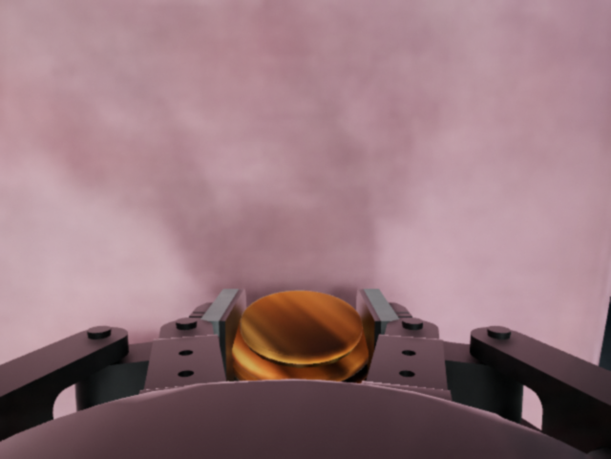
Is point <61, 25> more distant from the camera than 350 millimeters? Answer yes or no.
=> no
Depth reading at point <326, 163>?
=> 157 millimeters
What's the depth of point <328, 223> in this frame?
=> 163 millimeters
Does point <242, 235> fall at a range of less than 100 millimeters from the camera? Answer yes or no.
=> no
